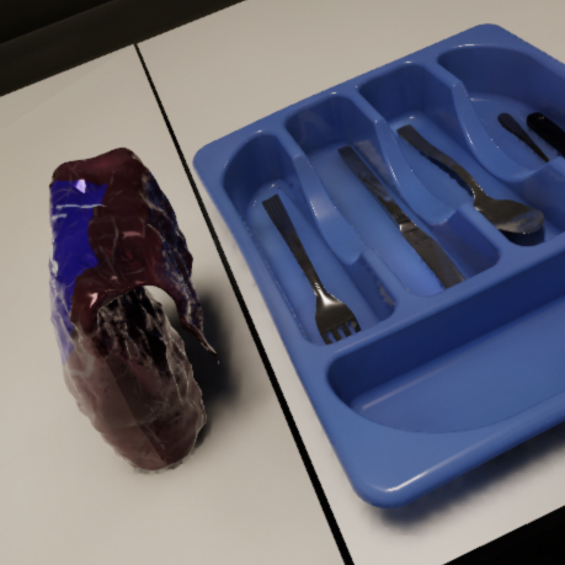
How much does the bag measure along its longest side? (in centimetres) approx. 17.5 cm
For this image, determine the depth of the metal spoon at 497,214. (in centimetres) approx. 40.7 cm
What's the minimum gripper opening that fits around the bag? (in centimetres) approx. 7.3 cm
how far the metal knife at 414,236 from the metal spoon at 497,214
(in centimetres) approx. 6.2 cm
